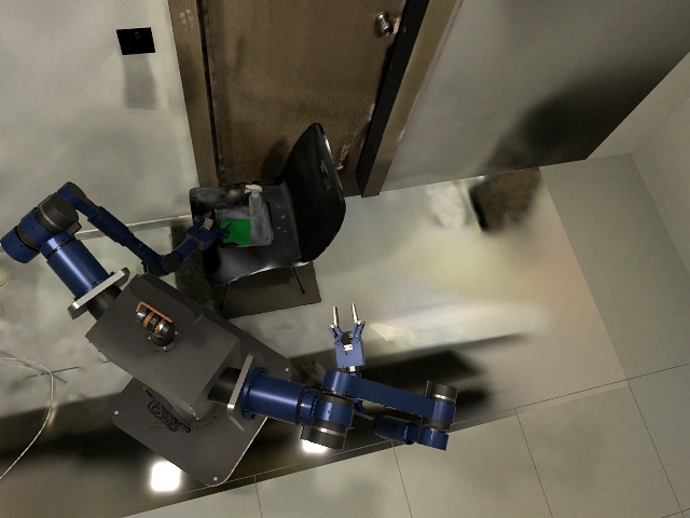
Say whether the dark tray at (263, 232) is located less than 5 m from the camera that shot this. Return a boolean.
true
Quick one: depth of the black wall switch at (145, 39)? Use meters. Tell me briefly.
Around 1.69 m.
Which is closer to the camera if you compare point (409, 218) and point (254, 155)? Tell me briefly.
Point (254, 155) is the nearer one.
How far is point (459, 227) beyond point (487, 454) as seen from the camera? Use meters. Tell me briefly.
Something like 0.42 m.
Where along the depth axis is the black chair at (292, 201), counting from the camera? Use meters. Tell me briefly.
I'd estimate 2.37 m.
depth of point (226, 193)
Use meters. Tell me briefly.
Roughly 2.38 m.
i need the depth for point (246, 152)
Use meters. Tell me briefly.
Estimated at 2.52 m.
